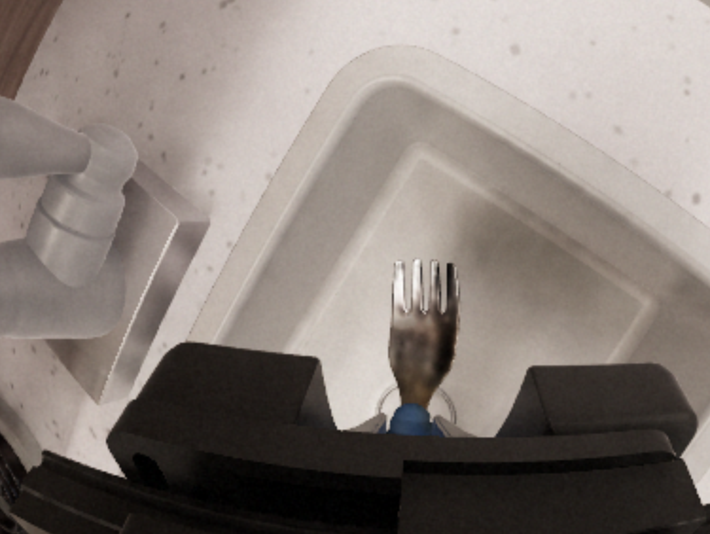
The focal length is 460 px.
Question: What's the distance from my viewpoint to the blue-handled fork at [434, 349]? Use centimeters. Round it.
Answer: Approx. 16 cm.

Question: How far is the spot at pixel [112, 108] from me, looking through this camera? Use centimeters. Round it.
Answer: Approx. 18 cm.

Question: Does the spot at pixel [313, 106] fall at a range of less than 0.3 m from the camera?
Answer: Yes.

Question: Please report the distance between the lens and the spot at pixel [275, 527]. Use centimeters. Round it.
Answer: Approx. 4 cm.

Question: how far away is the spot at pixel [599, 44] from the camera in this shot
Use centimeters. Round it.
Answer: Approx. 12 cm.

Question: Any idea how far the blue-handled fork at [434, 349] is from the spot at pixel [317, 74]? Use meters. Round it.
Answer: Approx. 0.10 m.

